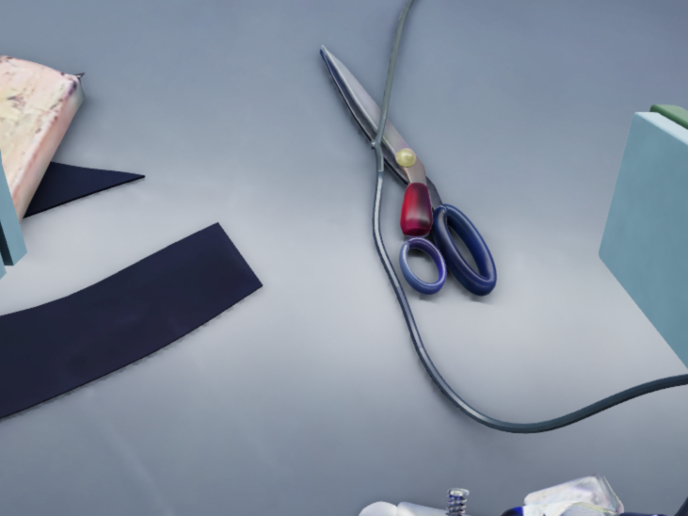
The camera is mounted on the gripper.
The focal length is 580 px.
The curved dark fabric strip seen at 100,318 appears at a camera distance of 43.4 centimeters.
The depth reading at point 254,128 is 52.6 centimeters.
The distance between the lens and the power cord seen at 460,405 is 44.4 centimeters.
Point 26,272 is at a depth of 44.1 centimeters.
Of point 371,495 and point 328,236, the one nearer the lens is point 371,495.
